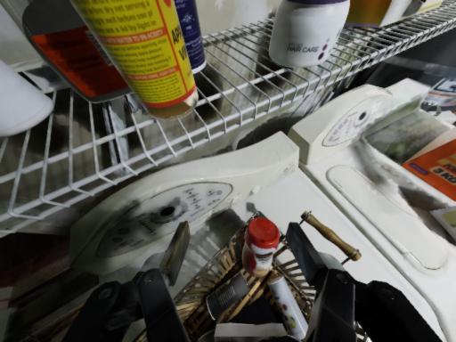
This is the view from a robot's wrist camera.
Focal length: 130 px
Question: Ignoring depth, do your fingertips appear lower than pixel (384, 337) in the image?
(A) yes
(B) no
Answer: B

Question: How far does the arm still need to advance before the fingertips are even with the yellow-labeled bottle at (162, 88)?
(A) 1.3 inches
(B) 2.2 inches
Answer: B

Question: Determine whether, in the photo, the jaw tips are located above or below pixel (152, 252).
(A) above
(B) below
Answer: A

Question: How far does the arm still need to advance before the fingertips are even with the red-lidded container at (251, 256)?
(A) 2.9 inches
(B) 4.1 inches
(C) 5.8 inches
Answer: A

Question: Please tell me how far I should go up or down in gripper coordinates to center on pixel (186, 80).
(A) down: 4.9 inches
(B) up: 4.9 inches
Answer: B

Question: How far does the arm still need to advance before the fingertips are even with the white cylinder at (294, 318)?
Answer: 0.6 inches

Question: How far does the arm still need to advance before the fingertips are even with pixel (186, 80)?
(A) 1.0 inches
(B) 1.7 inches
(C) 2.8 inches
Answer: C

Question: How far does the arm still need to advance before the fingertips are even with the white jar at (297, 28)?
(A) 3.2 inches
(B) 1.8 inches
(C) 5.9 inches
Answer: C

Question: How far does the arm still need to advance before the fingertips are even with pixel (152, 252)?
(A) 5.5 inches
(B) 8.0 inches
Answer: A

